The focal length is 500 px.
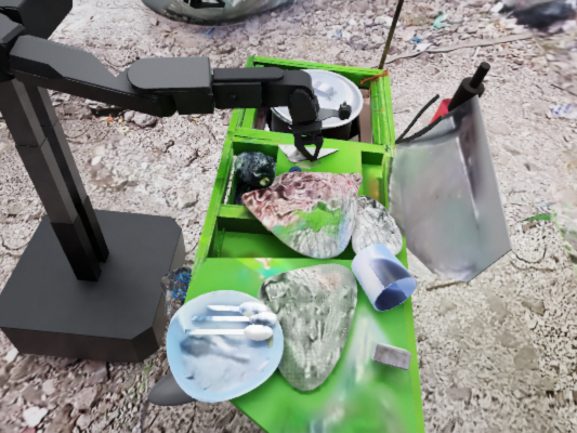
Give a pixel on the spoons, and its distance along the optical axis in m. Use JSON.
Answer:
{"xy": [260, 312], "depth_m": 0.910}

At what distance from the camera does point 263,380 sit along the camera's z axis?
833 millimetres

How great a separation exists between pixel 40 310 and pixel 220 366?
131.2cm

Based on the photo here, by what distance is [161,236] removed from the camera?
7.085ft

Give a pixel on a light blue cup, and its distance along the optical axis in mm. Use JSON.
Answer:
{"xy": [381, 276], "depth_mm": 917}

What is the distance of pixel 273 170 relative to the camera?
129.9cm

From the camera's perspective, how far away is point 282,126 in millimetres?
1404

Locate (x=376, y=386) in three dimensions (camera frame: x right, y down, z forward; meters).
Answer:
(0.154, 0.298, 0.867)

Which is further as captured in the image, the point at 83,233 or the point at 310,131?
the point at 83,233

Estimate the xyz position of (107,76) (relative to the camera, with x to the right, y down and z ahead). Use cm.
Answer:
(-37.0, -28.8, 103.1)

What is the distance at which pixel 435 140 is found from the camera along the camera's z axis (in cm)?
116.7

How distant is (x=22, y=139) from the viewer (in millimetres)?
1459

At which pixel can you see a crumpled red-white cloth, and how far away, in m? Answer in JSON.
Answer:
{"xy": [296, 205], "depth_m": 1.061}

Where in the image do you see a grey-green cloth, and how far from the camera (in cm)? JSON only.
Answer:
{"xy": [325, 302], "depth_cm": 94.1}

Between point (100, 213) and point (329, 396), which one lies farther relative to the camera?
point (100, 213)

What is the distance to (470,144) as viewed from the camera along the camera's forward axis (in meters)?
1.052

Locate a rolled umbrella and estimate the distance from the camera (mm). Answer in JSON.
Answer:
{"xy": [462, 92], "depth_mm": 1123}

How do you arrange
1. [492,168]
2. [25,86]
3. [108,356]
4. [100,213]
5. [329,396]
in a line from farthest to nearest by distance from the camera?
1. [100,213]
2. [108,356]
3. [25,86]
4. [492,168]
5. [329,396]

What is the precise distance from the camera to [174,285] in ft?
4.363

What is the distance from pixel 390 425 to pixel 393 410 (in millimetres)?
27

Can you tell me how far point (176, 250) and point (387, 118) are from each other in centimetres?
114.9

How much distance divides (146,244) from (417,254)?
1361mm
